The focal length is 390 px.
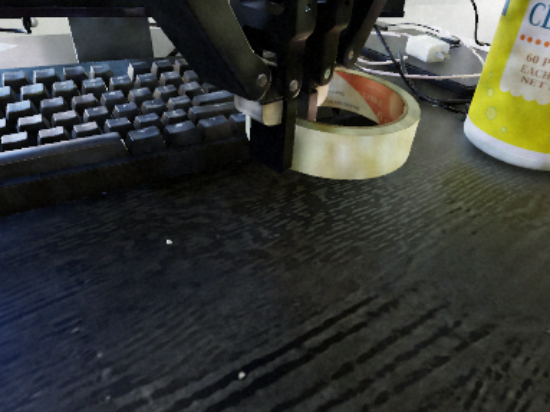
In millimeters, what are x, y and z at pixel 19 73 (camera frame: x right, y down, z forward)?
(-186, -101, 311)

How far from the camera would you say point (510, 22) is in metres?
0.278

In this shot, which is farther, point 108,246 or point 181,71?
point 181,71

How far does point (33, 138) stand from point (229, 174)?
123 mm

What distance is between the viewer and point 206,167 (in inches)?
11.54

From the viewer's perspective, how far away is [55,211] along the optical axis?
25.7 centimetres

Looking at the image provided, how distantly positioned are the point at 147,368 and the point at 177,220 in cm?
9.5

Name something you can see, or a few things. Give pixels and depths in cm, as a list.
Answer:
- white adapter (430,52): 49.1 cm
- beige tape roll (395,131): 17.3 cm

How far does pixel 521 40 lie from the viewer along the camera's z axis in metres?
0.270

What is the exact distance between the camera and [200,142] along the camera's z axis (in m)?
0.286

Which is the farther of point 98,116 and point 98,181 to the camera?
point 98,116

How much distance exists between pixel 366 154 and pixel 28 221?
20.1 cm

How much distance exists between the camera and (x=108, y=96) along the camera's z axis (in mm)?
303

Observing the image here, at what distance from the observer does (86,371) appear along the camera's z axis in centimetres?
17.8

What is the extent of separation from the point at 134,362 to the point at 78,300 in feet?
0.156

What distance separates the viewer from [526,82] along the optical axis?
278mm

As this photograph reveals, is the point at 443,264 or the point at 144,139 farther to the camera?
the point at 144,139

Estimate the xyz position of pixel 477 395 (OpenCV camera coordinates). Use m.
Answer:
(0.089, 0.082, 0.165)
